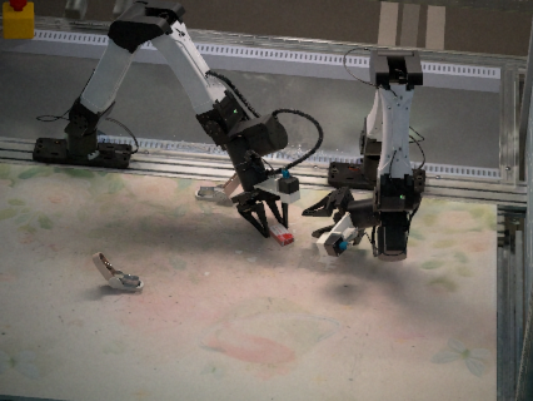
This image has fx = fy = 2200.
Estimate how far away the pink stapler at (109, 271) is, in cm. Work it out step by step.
Physical size ≈ 10.6 cm
Edges: (92, 260), (138, 291)
Size in the image = √((138 − 92)² + (291 − 260)²) = 55 px
Depth = focal length × physical size / size in the image = 2200 × 10.6 / 55 = 424.0 cm
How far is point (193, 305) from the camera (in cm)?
418.3
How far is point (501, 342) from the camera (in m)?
4.17
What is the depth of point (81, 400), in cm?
395.2
